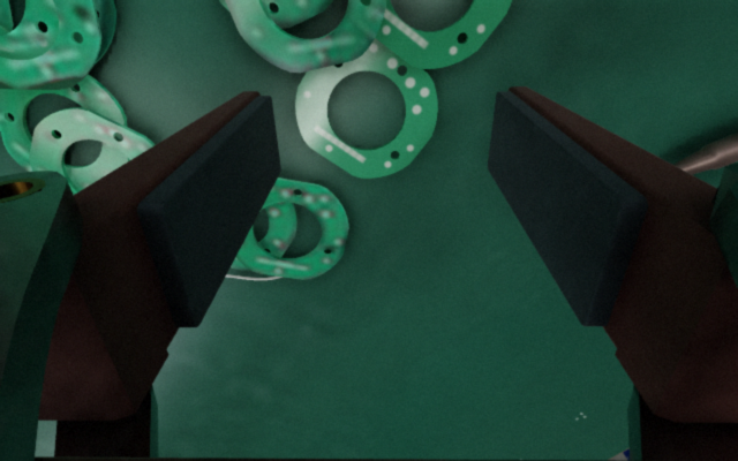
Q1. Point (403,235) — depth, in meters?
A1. That's 0.156 meters.

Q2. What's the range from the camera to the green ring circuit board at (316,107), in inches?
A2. That's 5.1 inches.

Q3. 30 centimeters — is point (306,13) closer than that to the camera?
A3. Yes

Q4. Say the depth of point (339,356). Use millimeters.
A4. Estimated at 188 millimeters.

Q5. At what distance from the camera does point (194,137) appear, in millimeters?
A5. Point (194,137) sits about 69 millimeters away.

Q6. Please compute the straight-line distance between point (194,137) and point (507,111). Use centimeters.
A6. I'd say 6.3 centimeters.

